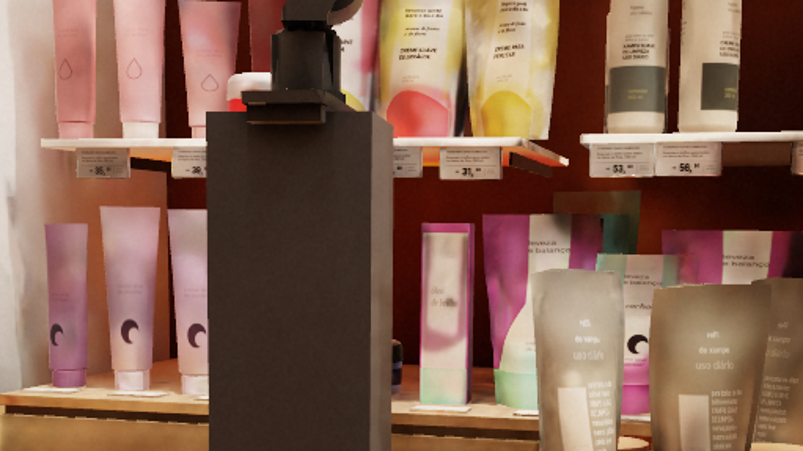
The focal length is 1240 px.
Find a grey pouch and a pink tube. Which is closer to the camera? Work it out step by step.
Grey pouch: at (729, 326), depth ≈ 102.9 cm
Pink tube: at (82, 58), depth ≈ 140.8 cm
Depths: 102.9 < 140.8
Closer: grey pouch
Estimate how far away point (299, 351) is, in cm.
104.3
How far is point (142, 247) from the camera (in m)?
1.42
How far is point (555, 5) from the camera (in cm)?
127.2
